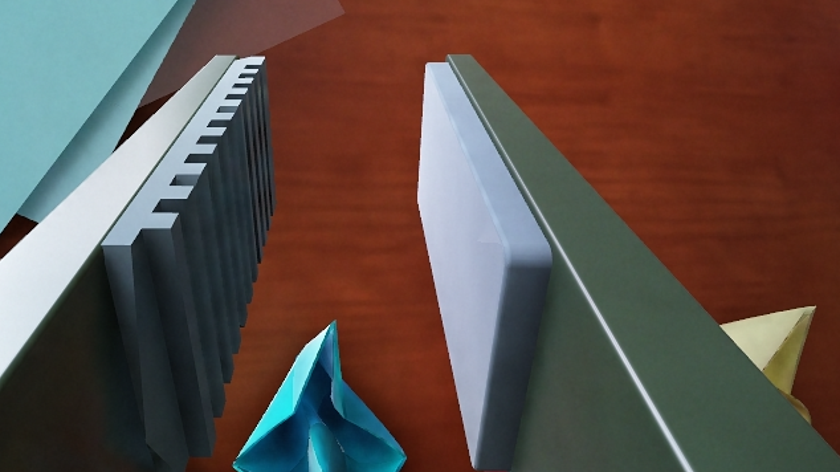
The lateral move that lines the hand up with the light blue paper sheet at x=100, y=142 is 67 mm left.
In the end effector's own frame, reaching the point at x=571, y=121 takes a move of 75 mm right, 35 mm down and 95 mm forward.
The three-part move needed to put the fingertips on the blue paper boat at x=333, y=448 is 2 mm left, 89 mm down and 13 mm forward.
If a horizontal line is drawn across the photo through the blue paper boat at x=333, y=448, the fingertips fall above it.
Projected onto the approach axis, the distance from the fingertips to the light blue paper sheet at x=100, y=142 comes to 57 mm.
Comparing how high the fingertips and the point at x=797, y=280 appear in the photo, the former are higher.
